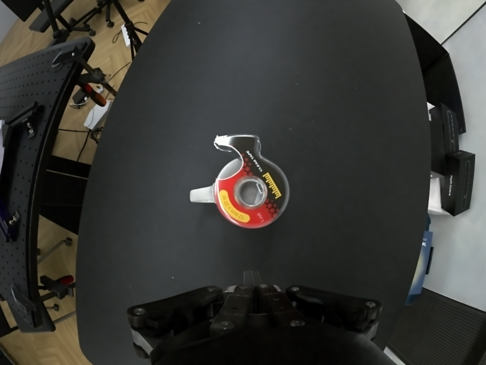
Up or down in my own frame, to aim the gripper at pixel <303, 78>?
Up.
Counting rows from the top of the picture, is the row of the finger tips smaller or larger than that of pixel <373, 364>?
Smaller.
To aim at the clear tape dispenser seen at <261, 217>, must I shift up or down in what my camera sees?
Up.
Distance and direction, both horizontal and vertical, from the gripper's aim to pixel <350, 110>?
Right 0.195 meters, up 0.240 meters.
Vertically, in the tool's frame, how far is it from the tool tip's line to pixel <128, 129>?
Up 0.207 meters.
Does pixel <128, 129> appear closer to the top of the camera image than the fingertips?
Yes.
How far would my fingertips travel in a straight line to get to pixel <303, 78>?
0.358 meters.
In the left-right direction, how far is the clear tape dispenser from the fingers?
Right 0.009 meters.
